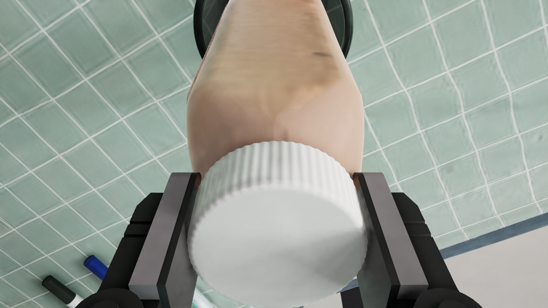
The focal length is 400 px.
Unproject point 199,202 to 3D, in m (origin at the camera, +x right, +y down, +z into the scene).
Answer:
(-0.016, 0.010, 0.086)

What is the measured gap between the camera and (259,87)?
104mm

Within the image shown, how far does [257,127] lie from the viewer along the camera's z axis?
96 millimetres

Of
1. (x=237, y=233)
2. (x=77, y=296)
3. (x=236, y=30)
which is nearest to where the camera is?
(x=237, y=233)

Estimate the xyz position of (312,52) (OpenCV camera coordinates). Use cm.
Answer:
(1.2, -3.2, 12.5)

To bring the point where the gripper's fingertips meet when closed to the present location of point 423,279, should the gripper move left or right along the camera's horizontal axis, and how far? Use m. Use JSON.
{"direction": "right", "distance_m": 0.026}

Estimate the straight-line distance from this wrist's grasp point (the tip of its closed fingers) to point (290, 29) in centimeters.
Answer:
7.6

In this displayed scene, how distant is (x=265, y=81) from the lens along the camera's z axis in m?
0.107

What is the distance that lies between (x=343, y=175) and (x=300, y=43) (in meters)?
0.060

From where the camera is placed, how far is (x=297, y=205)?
8.0 centimetres

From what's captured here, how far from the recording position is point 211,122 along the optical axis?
0.333ft

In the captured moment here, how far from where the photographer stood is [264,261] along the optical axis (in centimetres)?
8.9

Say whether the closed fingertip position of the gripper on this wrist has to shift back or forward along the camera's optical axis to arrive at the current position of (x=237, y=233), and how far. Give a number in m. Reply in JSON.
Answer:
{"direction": "back", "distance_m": 0.018}

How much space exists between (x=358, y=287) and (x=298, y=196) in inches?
26.14

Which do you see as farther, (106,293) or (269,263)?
(269,263)

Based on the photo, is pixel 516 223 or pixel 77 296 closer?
pixel 516 223

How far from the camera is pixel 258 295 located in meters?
0.096

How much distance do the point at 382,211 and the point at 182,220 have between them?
0.043 m

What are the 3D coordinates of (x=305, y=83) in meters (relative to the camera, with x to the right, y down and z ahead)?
(0.008, -0.019, 0.105)

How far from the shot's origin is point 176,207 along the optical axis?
8.8 cm

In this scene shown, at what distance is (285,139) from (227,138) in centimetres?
1.5

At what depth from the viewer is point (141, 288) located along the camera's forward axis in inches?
2.79

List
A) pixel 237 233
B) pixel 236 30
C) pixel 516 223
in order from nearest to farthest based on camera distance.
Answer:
pixel 237 233
pixel 236 30
pixel 516 223

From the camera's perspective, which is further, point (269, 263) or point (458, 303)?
point (269, 263)

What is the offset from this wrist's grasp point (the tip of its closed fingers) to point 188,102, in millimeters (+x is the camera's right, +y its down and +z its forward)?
(-25, -30, 9)
